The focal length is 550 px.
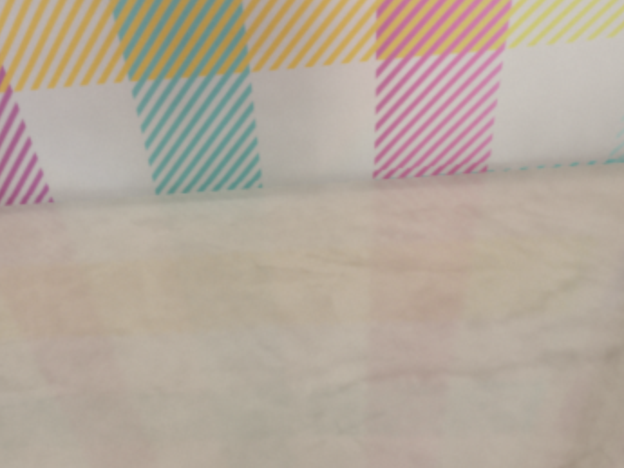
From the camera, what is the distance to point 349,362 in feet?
0.831

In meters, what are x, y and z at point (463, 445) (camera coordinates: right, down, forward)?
(0.060, 0.085, 0.210)

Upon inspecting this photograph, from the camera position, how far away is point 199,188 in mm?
451

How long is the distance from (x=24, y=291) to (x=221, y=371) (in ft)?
0.491

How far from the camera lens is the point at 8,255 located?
0.356m

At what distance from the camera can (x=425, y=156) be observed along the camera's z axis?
443 mm

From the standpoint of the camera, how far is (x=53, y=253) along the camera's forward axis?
0.354 m

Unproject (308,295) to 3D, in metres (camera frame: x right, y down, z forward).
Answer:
(-0.003, 0.037, 0.301)

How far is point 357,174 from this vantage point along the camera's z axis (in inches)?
17.64

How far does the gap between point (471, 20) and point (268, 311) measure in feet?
0.802

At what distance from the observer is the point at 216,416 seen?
22.7 centimetres

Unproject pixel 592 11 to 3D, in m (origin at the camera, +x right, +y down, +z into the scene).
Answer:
(0.179, -0.138, 0.398)

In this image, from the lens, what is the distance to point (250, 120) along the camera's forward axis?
1.395 feet

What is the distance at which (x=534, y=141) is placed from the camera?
0.439 m
